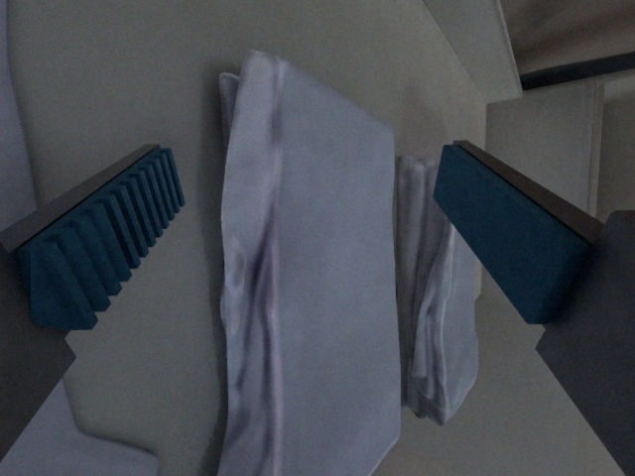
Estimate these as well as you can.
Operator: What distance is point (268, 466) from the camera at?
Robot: About 19.4 centimetres from the camera.
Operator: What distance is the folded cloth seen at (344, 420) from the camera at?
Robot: About 26.3 centimetres from the camera.
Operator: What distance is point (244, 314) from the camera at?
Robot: About 20.5 centimetres from the camera.
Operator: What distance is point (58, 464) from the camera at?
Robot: About 14.1 centimetres from the camera.
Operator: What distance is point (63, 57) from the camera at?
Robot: About 14.0 centimetres from the camera.
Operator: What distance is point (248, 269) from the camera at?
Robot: About 20.5 centimetres from the camera.
